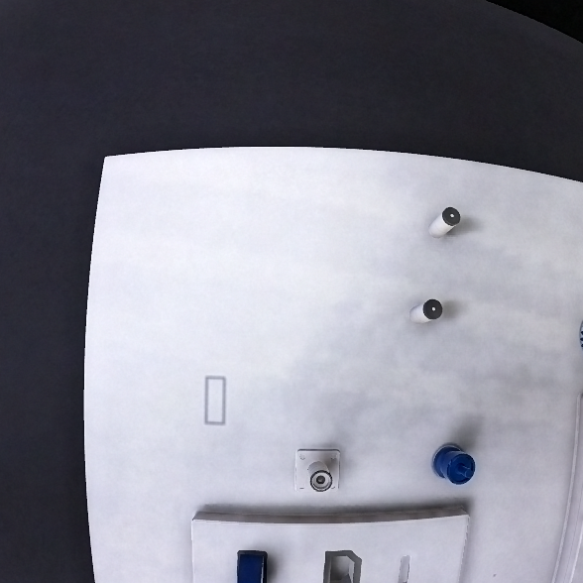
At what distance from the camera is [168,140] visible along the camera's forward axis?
0.187 metres

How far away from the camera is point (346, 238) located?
0.566ft

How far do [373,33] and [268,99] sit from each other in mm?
80

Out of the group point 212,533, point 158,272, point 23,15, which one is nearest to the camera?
point 212,533

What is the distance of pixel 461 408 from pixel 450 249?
0.069 m

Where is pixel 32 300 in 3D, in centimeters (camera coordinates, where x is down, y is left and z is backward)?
(0.2, 12.4, -17.1)

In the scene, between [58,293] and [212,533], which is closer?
[212,533]

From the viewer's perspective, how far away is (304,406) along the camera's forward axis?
16.0cm

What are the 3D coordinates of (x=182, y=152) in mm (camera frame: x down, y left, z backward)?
(-65, 49, -179)

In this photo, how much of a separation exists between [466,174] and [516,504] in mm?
156

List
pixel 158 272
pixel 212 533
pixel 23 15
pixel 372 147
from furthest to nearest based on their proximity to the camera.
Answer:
pixel 23 15
pixel 372 147
pixel 158 272
pixel 212 533

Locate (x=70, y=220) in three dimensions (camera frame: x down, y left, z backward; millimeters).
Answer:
(-37, 106, -178)

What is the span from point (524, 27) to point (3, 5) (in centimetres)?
38.1

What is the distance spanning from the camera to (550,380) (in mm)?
164

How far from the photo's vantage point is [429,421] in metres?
0.159

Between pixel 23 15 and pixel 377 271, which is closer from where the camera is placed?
pixel 377 271

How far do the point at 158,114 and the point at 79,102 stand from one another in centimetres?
5.1

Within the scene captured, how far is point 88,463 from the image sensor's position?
0.152 m

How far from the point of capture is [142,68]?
19.6 cm

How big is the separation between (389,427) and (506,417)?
0.184 feet

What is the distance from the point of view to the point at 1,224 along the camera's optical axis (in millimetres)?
178

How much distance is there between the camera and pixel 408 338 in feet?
0.543

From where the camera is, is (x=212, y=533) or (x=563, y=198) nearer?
(x=212, y=533)
